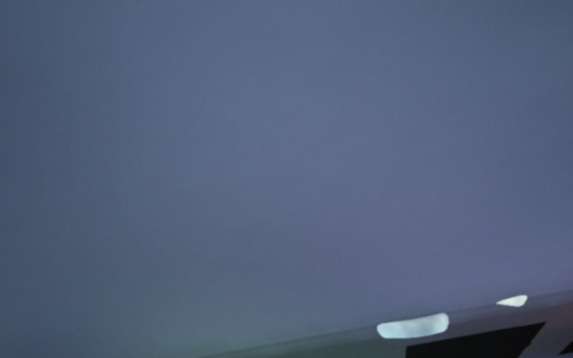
**Estimate depth: the spot at (409,334). Roughly is fine.**
0.39 meters

**what is distance between the spot at (407,331) and the spot at (508,302)
Roughly is fine.**
0.07 meters

**how far away is the spot at (387,323) from the camera in this shot
Roughly is fine.**
0.40 meters

**distance from camera to the spot at (407,331)? Roughly is fine.**
0.39 meters

